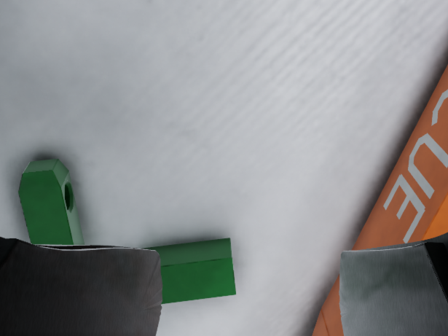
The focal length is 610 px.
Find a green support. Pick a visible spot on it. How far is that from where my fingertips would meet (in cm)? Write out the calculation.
Where the fingertips would meet: at (244, 243), depth ≈ 11.6 cm
Green support: at (53, 197), depth ≈ 17.5 cm
Forward = object depth - fingertip depth = 17.5 - 11.6 = 5.9 cm
Right of the fingertips ≈ -5.7 cm
Down from the fingertips ≈ -0.2 cm
Distance = sqrt(forward^2 + right^2 + down^2) = sqrt(5.9^2 + (-5.7)^2 + (-0.2)^2) = 8.2 cm
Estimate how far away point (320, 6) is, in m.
0.176
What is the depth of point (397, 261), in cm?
7.1
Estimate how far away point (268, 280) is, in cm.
20.8
